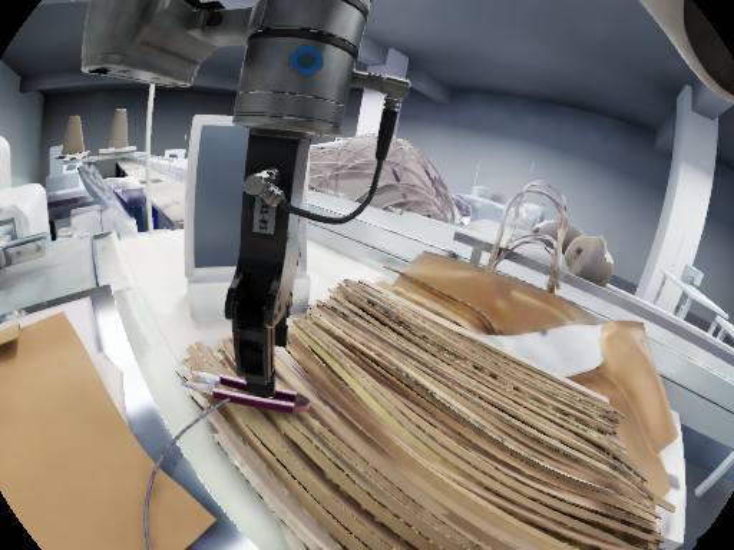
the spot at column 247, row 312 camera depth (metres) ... 0.140
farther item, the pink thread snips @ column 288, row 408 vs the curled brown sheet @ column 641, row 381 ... curled brown sheet
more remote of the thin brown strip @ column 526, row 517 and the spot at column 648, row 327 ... spot at column 648, row 327
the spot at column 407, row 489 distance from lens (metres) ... 0.161
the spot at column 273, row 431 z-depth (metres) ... 0.191
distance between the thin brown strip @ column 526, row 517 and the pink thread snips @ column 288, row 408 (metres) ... 0.199
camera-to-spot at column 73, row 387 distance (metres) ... 0.136
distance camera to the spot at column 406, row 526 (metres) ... 0.136
